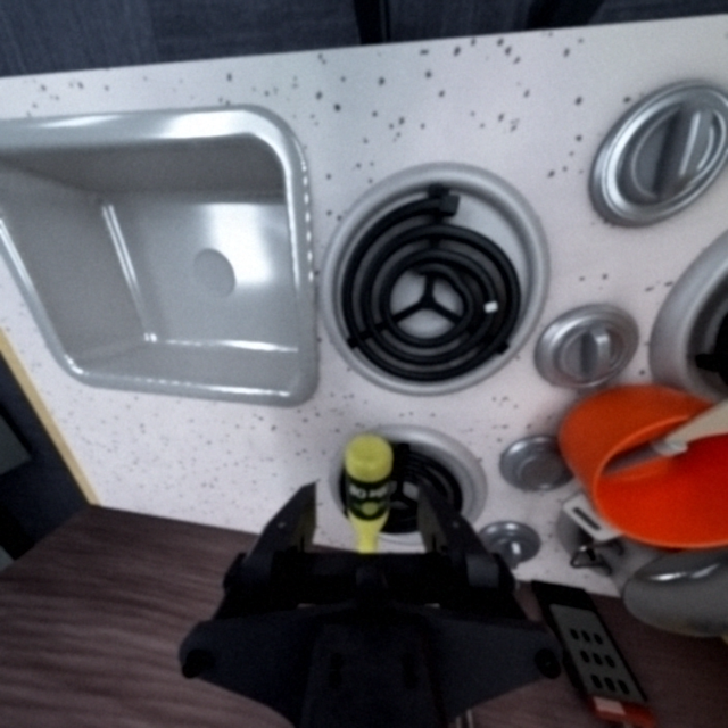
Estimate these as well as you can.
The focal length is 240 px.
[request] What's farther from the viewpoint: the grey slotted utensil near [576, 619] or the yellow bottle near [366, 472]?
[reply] grey slotted utensil
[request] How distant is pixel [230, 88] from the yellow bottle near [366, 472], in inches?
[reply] 9.1
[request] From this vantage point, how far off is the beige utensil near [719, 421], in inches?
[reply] 4.1
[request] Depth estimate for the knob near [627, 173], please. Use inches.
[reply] 4.4
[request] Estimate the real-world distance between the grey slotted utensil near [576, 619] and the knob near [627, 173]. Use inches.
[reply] 12.8
